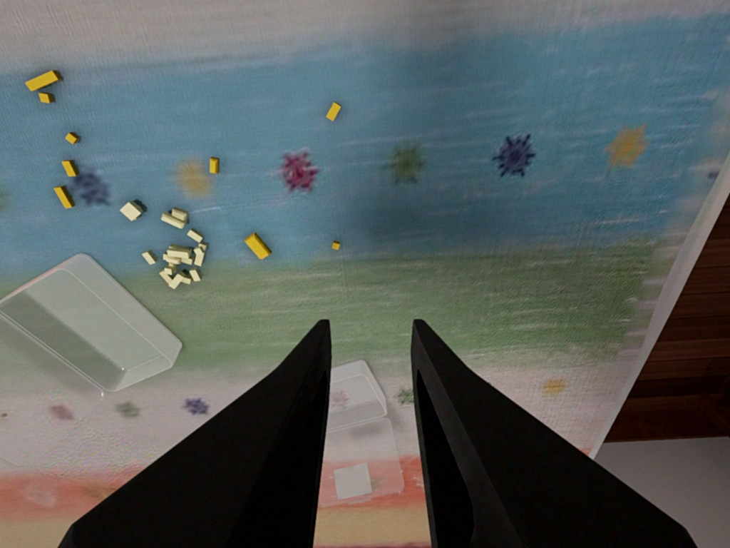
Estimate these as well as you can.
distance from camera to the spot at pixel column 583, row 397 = 320 millimeters.
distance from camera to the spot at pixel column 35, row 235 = 233 millimeters.
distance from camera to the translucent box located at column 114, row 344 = 281 millimeters.
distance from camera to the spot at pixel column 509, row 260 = 245 millimeters.
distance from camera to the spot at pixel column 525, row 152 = 207 millimeters.
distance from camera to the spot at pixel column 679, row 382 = 1423 millimeters.
